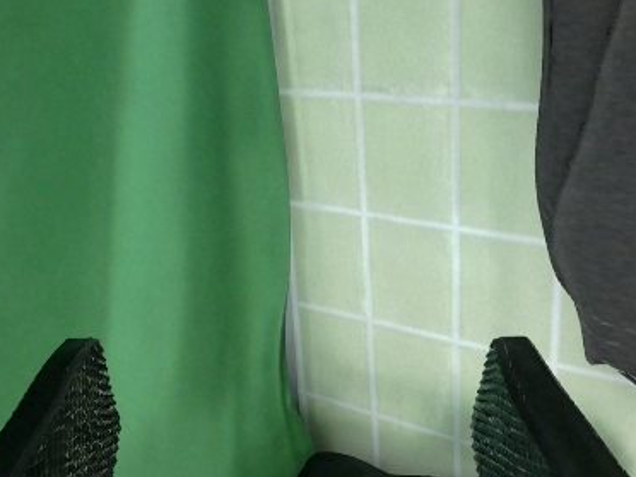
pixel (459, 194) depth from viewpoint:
30.4 cm
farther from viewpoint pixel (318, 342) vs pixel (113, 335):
pixel (318, 342)
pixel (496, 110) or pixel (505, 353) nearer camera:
pixel (505, 353)
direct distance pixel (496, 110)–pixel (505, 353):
17.7 cm
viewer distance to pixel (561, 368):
30.4 cm
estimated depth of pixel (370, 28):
30.3 cm
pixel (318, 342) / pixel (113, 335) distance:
10.3 cm
